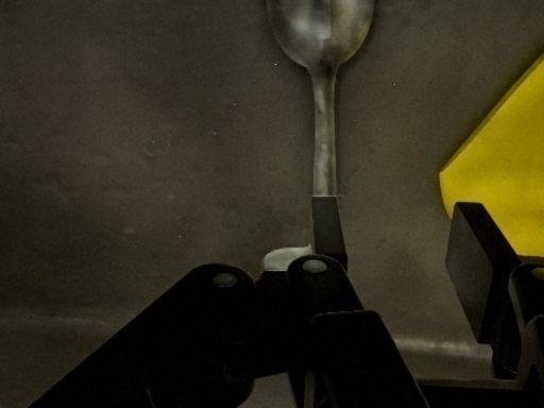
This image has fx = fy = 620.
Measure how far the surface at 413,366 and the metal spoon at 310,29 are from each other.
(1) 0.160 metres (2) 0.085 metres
1
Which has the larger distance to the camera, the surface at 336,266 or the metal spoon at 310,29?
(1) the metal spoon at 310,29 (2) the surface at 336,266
1
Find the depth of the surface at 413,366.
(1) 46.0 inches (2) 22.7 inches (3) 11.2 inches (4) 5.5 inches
3
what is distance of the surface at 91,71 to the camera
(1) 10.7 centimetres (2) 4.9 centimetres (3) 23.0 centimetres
3
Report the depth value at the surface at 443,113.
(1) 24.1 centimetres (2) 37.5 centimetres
1
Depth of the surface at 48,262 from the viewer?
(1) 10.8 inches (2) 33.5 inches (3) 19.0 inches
1
